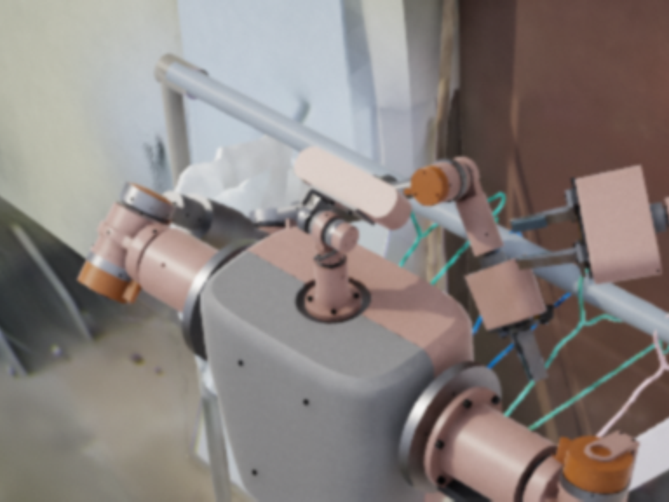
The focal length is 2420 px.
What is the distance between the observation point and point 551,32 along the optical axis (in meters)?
4.35

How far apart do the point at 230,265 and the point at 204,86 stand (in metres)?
0.85

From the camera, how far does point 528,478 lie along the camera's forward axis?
276.0 centimetres

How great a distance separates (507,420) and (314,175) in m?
0.37

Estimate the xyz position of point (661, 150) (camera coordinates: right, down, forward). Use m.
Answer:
(0.577, -0.177, 4.279)

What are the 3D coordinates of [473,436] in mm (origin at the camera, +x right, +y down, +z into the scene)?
(160, 214, 2799)

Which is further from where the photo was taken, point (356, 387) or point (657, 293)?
point (657, 293)

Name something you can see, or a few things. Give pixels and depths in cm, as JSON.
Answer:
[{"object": "metal drying rail", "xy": [276, 126], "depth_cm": 369.0}]

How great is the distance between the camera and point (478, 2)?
14.685 ft

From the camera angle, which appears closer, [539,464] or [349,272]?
[539,464]

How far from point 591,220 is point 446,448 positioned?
1.156 ft

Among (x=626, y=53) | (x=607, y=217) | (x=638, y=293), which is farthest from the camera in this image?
(x=638, y=293)

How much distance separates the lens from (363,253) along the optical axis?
2.98 m

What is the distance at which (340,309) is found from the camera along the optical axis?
2897 millimetres

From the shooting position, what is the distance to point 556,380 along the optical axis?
16.028 feet

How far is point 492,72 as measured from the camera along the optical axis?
454.7 cm

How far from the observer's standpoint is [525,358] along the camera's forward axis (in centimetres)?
333.8

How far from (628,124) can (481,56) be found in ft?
1.21
